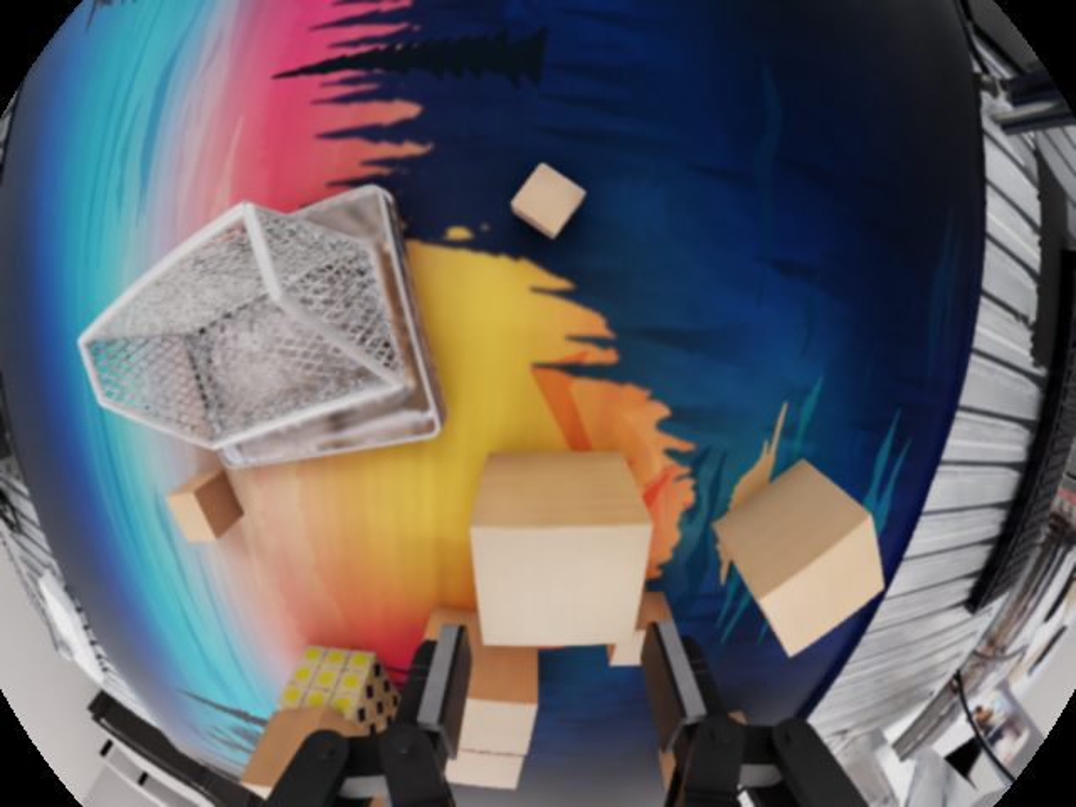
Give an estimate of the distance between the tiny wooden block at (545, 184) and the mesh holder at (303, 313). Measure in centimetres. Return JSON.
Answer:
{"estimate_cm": 9.2}
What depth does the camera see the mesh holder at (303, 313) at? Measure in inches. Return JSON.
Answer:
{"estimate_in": 3.6}
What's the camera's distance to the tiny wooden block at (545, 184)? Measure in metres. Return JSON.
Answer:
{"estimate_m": 0.133}
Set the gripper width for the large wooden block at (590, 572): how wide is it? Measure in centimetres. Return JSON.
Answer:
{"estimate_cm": 5.9}
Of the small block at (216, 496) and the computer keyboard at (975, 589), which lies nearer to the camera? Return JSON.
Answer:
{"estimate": "small block"}
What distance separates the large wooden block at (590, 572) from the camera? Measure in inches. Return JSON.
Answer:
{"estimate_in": 5.3}
